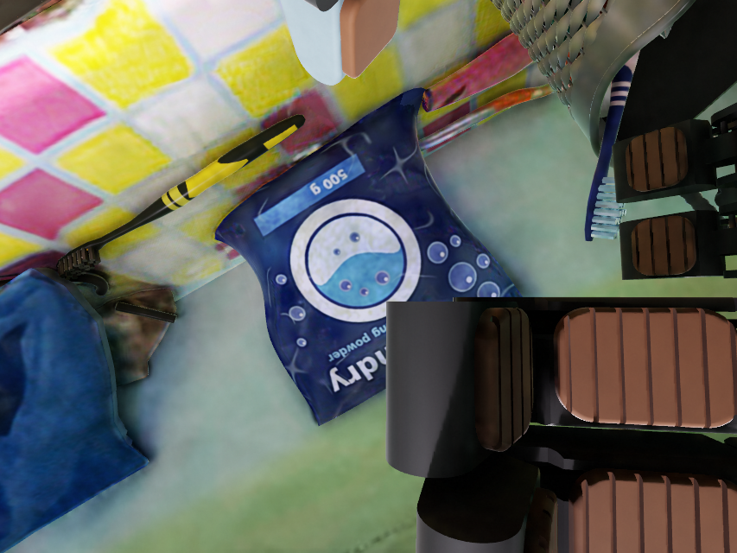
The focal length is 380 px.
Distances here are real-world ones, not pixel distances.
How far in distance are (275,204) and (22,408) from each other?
0.648ft

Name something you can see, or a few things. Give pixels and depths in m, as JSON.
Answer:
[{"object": "dark blue detergent pouch", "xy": [337, 277], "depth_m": 0.254}]

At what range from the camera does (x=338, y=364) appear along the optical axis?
0.27m

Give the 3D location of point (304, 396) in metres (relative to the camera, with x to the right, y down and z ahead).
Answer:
(-0.048, 0.090, 0.288)

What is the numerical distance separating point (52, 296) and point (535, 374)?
0.28 m

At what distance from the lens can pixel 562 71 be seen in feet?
0.52

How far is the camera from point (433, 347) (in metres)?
0.04

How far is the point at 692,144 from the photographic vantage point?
0.347 feet

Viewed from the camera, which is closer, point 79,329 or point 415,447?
point 415,447

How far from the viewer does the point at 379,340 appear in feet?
0.85

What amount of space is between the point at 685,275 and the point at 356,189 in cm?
18.4

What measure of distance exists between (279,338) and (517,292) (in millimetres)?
177

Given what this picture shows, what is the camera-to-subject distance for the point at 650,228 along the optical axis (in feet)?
0.37

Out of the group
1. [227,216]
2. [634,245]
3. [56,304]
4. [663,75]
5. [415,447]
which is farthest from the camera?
[227,216]

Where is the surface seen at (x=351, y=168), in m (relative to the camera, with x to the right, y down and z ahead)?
(-0.011, -0.072, 0.253)

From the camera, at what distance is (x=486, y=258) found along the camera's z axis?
25.8 centimetres

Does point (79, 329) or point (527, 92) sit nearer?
point (79, 329)

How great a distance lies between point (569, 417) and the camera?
5.9 cm
